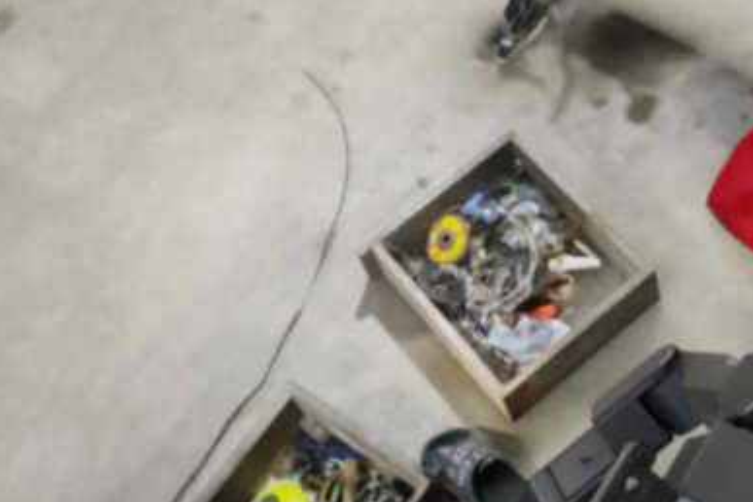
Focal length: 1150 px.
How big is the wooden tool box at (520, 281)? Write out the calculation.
Real size ≈ 47.7 cm
Edges: (429, 192), (593, 354)
Size in the image = √((593 − 429)² + (354 − 192)²) = 231 px
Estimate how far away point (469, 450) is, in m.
2.065
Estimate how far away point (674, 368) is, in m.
1.711
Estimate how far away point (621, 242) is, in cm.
223.0
